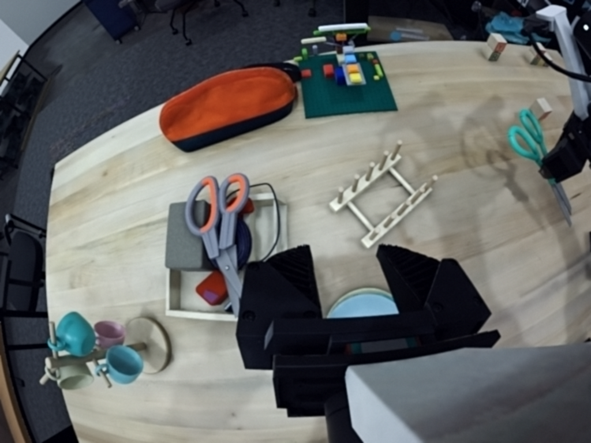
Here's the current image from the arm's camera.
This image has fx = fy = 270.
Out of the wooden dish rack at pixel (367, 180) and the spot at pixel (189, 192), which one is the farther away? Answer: The spot at pixel (189, 192).
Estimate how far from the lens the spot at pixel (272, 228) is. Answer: Around 15.0 in.
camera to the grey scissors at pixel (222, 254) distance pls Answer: Around 12.2 in.
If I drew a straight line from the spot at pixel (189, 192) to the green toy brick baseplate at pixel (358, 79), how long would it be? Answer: Around 12.8 in.
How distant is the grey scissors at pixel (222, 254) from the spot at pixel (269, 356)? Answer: Around 8.5 in.
